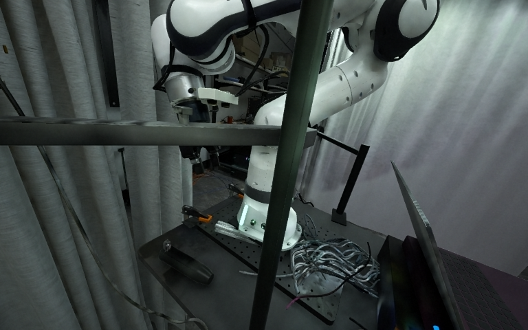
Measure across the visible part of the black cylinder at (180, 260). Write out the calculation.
Physical size ≈ 15.2 cm
Edge pixels: (162, 248), (211, 281)
Size in the image = √((211 − 162)² + (281 − 248)²) = 59 px
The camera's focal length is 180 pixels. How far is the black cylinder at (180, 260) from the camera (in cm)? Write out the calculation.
Distance = focal length × physical size ÷ size in the image = 180 × 15.2 ÷ 59 = 46.4 cm
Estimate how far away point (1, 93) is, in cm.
34.5
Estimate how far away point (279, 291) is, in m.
0.442
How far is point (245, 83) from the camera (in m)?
0.474
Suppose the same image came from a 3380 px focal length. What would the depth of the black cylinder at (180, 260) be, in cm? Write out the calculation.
Distance = focal length × physical size ÷ size in the image = 3380 × 15.2 ÷ 59 = 870.8 cm
